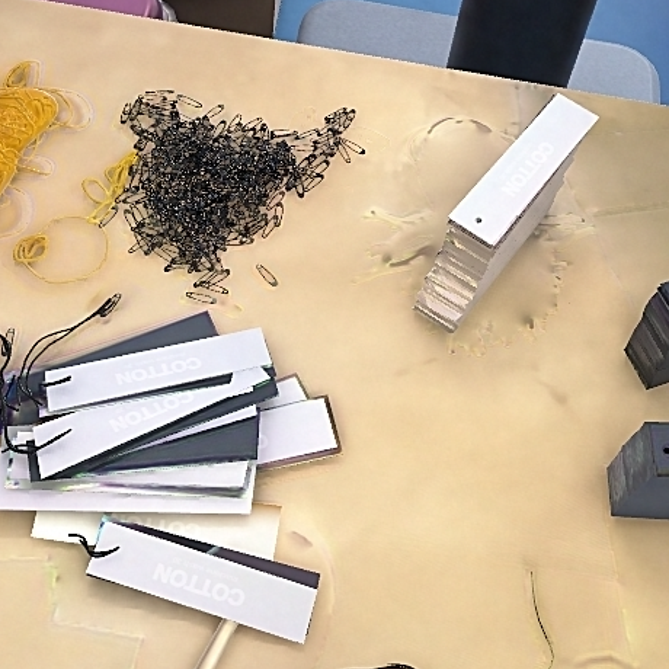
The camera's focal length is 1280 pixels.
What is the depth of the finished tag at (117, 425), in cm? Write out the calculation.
Physical size ≈ 13.5 cm
Edges: (38, 454), (265, 372)
Size in the image = √((265 − 38)² + (454 − 372)²) = 241 px
Distance = focal length × physical size ÷ size in the image = 1280 × 13.5 ÷ 241 = 71.7 cm
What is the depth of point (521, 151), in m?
0.762
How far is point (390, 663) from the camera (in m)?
0.677
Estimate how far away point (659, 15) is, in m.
2.127
